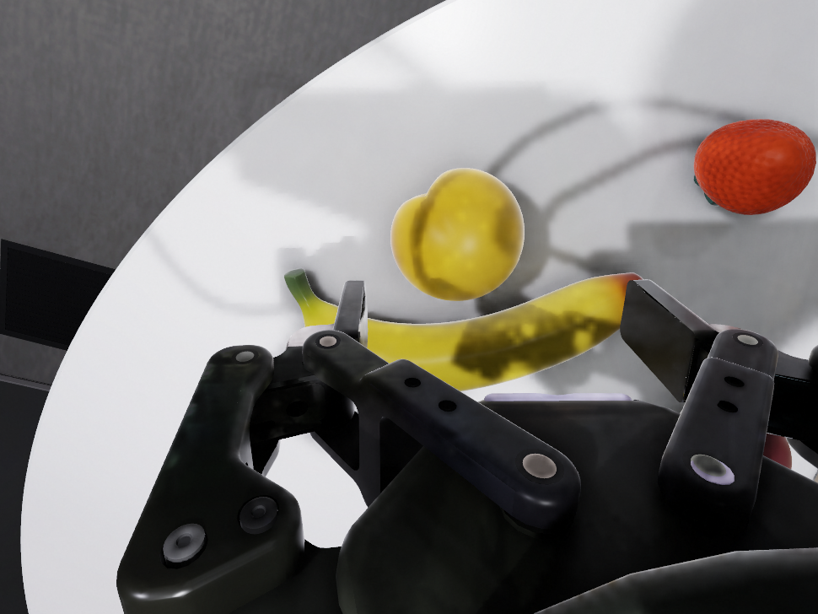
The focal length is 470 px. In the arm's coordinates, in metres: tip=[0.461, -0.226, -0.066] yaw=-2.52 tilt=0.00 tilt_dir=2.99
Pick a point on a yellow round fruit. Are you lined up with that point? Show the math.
Yellow round fruit: pixel (454, 232)
Spot straight below the gripper: (474, 261)
Gap right in the image ≈ -0.008 m
Gap up in the image ≈ 0.012 m
Image right, in the arm's axes = (cos(yaw), sin(yaw)) = (cos(-2.52), sin(-2.52)) = (-0.813, -0.582)
Image up, in the arm's axes = (-sin(yaw), cos(yaw)) = (0.582, -0.813)
Move = gap right · image right + gap up · image up = -0.008 · (-0.813, -0.582) + 0.012 · (0.582, -0.813) = (0.013, -0.005) m
Target = tip + move = (0.461, -0.226) + (0.013, -0.005) = (0.474, -0.231) m
Distance to move = √(0.013² + (-0.005)²) = 0.014 m
Lined up (within 0.02 m)? 0.014 < 0.02, so yes
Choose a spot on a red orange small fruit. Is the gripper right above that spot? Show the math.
Red orange small fruit: pixel (787, 164)
Spot straight below the gripper: (474, 261)
Gap right in the image ≈ 0.123 m
Gap up in the image ≈ 0.038 m
Image right, in the arm's axes = (cos(yaw), sin(yaw)) = (cos(-2.52), sin(-2.52)) = (-0.813, -0.582)
Image up, in the arm's axes = (-sin(yaw), cos(yaw)) = (0.582, -0.813)
Move = gap right · image right + gap up · image up = 0.123 · (-0.813, -0.582) + 0.038 · (0.582, -0.813) = (-0.078, -0.102) m
Target = tip + move = (0.461, -0.226) + (-0.078, -0.102) = (0.383, -0.328) m
Distance to move = √((-0.078)² + (-0.102)²) = 0.128 m
Lined up (within 0.02 m)? 0.128 ≥ 0.02, so no
